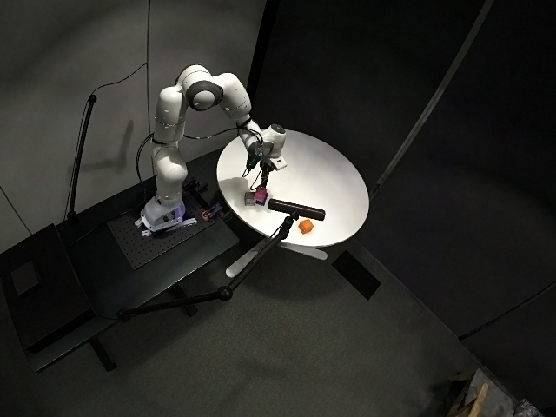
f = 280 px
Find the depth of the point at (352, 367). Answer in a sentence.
The point at (352, 367) is at a depth of 1.79 m.
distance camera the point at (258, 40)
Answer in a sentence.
The point at (258, 40) is at a depth of 2.10 m.
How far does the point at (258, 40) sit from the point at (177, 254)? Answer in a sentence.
The estimated distance from the point at (258, 40) to the point at (177, 254) is 1.88 m.
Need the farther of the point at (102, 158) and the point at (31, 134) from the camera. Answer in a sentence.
Out of the point at (102, 158) and the point at (31, 134), the one further from the camera is the point at (102, 158).
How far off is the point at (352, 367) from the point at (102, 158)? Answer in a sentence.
The distance of the point at (102, 158) from the point at (352, 367) is about 2.40 m.
